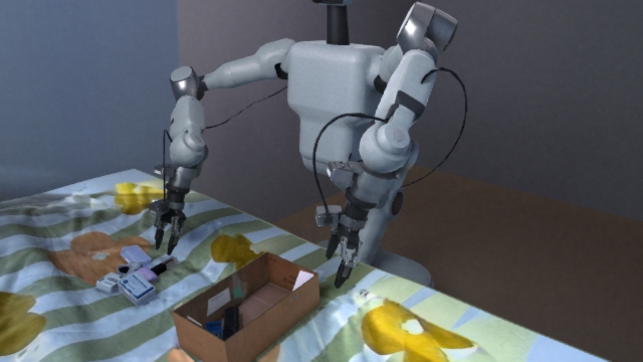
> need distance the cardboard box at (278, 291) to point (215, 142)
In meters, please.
1.31 m
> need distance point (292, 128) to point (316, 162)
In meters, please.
1.32 m
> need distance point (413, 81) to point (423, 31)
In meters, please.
0.16 m
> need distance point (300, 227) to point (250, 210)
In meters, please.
0.35 m
